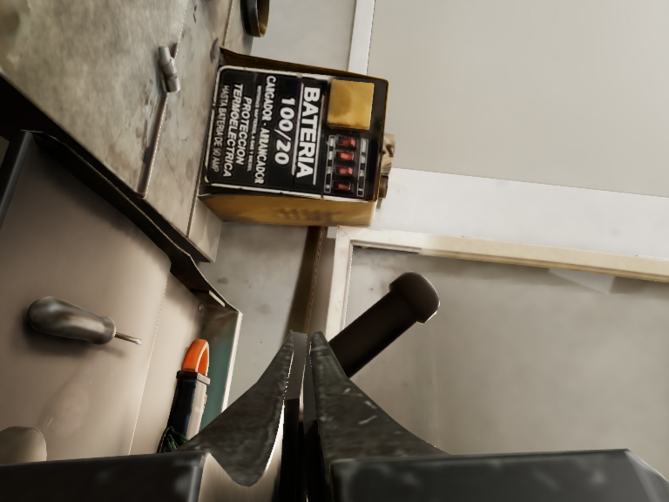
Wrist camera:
Input: Distance of the dark ring at (252, 24) relative to the spot at pixel (292, 442) (inches)? Leave out the unit.
Output: 37.1
Input: Need the farther of the yellow battery charger at (294, 124) and the spot at pixel (629, 144) from the camera.
Output: spot at pixel (629, 144)
Input: Need depth of the dark ring at (252, 24) from the camera. [inches] Leave out the unit.
Output: 35.7
Input: Distance, the spot at pixel (554, 123) to the yellow battery charger at (294, 124) (inches)? Leave out the unit.
Output: 22.7
